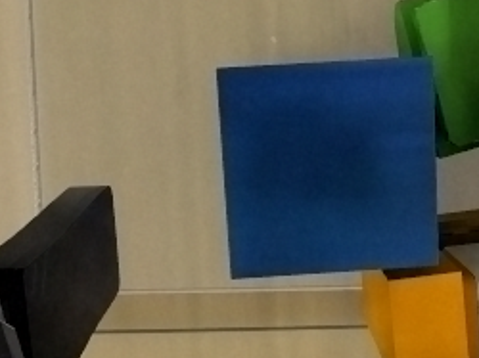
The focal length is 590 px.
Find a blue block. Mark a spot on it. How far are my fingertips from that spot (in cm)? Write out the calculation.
Where the fingertips would meet: at (309, 221), depth: about 12.0 cm
Blue block: at (340, 131), depth: about 14.3 cm
Ahead = object depth - fingertip depth = 14.3 - 12.0 = 2.3 cm
Right of the fingertips: about 0.8 cm
Down from the fingertips: about -1.9 cm
Distance = sqrt(ahead^2 + right^2 + down^2) = sqrt(2.3^2 + 0.8^2 + (-1.9)^2) = 3.1 cm
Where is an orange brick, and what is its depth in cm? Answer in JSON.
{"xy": [441, 326], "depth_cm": 15.3}
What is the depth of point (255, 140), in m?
0.143
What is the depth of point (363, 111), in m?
0.143
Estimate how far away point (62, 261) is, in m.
0.085
